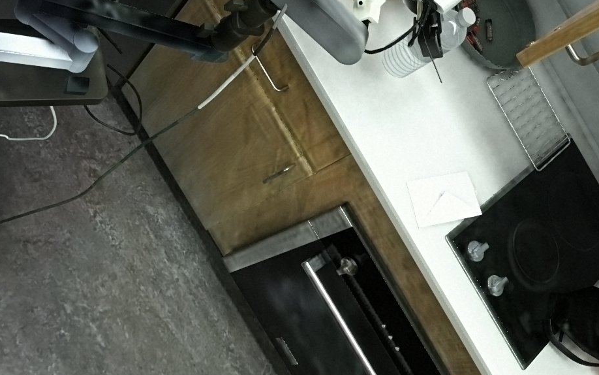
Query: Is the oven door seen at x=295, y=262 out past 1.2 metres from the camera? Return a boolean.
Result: true
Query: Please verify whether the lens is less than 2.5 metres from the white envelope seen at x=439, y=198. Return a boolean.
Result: true
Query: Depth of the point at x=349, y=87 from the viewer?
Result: 1.27 metres
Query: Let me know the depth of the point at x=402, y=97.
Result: 1.33 metres
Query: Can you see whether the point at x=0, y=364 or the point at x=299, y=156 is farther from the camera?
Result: the point at x=0, y=364
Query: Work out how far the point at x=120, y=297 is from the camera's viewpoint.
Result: 1.82 metres
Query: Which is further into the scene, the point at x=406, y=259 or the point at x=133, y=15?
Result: the point at x=406, y=259
